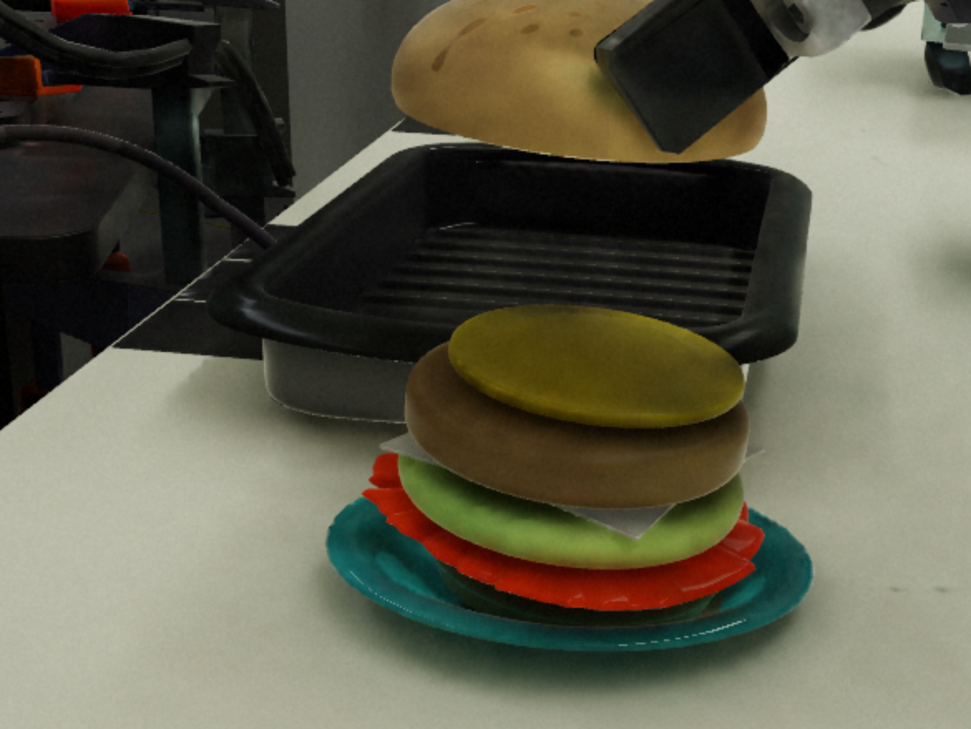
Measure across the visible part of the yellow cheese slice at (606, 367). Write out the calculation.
Real size ≈ 5.8 cm
Opposite edges: (448, 345), (745, 387)
Size in the image = √((745 − 448)² + (387 − 345)²) = 300 px
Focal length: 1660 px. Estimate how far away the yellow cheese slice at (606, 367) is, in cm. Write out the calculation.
Distance from the camera = focal length × real size / size in the image = 1660 × 5.8 / 300 = 32.1 cm
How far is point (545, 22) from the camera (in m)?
0.277
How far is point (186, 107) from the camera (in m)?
0.613
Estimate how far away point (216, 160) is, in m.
0.862
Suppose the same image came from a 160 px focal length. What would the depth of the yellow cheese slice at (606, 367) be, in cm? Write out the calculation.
Distance from the camera = focal length × real size / size in the image = 160 × 5.8 / 300 = 3.1 cm
